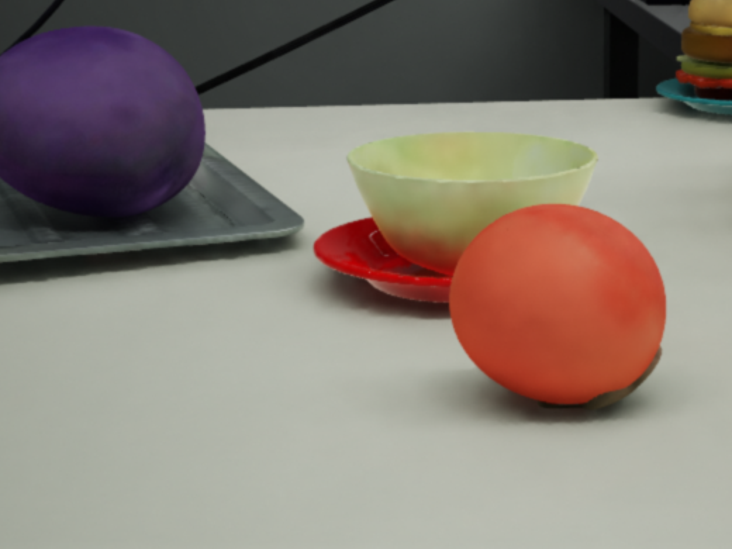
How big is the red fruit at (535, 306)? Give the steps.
True size ≈ 5.4 cm
Edges: (449, 306), (665, 306)
Size in the image = 665 - 449 = 216 px
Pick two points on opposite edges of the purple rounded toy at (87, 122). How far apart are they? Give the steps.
True size ≈ 6.8 cm
Edges: (87, 27), (87, 215)
Size in the image = 215 - 27 = 188 px
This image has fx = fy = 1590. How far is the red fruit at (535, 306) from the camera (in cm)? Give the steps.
Depth = focal length × true size / size in the image = 1590 × 5.4 / 216 = 39.8 cm
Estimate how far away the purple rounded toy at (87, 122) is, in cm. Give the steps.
Depth = focal length × true size / size in the image = 1590 × 6.8 / 188 = 57.5 cm
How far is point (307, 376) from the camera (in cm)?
43.4
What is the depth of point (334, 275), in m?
0.534
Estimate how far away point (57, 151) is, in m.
0.560
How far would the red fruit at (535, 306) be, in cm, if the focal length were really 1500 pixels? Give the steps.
Depth = focal length × true size / size in the image = 1500 × 5.4 / 216 = 37.5 cm
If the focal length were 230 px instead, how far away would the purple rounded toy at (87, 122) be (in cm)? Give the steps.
Depth = focal length × true size / size in the image = 230 × 6.8 / 188 = 8.3 cm
